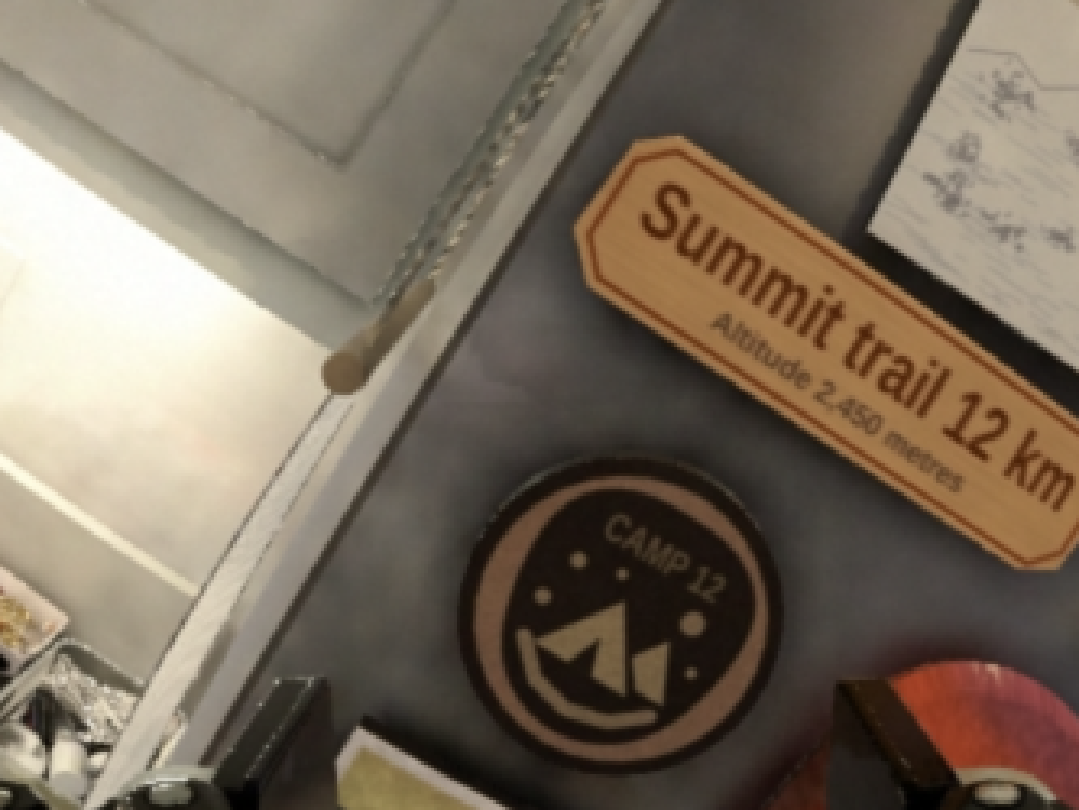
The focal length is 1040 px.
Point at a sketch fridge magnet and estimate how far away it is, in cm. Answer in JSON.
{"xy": [1006, 179], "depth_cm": 18.4}
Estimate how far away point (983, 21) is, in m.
0.184
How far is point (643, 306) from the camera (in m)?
0.180
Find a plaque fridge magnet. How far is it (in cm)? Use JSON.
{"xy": [918, 406], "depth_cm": 18.0}
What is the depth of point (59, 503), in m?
0.879
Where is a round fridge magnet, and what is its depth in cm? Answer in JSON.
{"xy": [575, 568], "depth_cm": 18.0}
